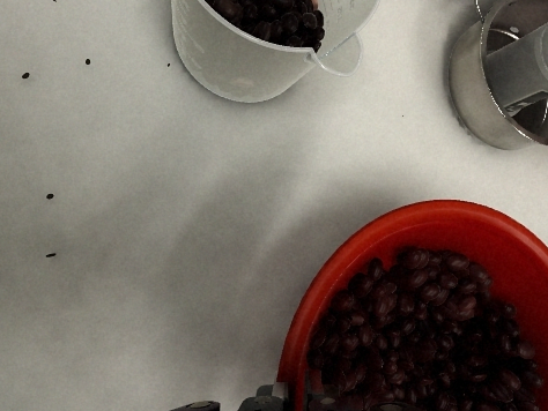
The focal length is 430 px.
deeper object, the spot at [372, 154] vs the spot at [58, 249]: spot at [372, 154]
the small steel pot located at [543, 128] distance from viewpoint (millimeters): 288
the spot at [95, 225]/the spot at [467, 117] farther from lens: spot at [467, 117]
